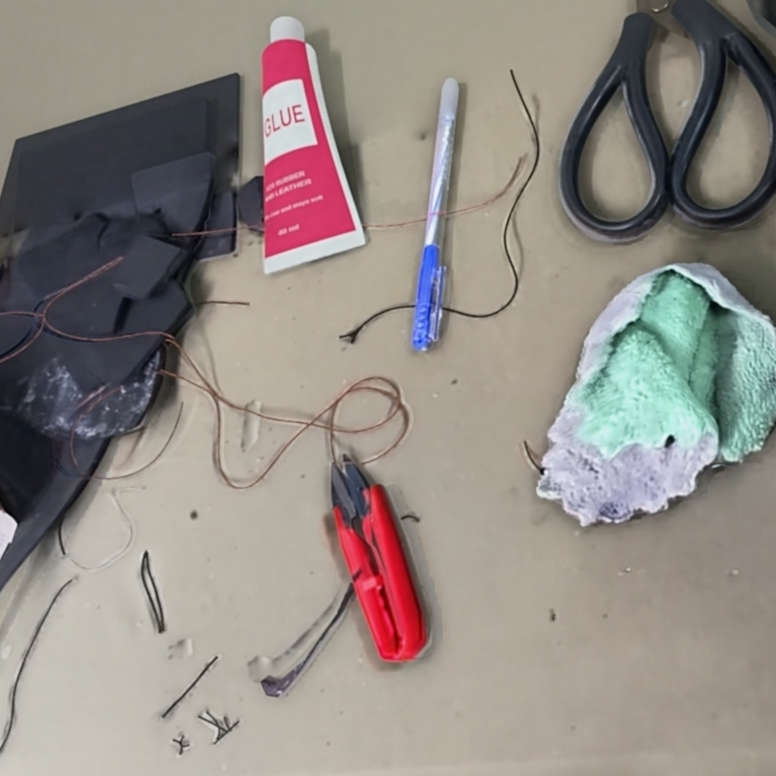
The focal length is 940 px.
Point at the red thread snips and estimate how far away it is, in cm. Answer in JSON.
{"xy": [394, 613], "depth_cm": 43.6}
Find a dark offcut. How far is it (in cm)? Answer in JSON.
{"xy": [168, 211], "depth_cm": 54.5}
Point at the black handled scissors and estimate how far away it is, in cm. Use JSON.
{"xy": [635, 42], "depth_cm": 45.6}
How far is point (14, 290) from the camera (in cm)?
58.7
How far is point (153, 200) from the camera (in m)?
0.551
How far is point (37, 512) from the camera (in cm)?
53.2
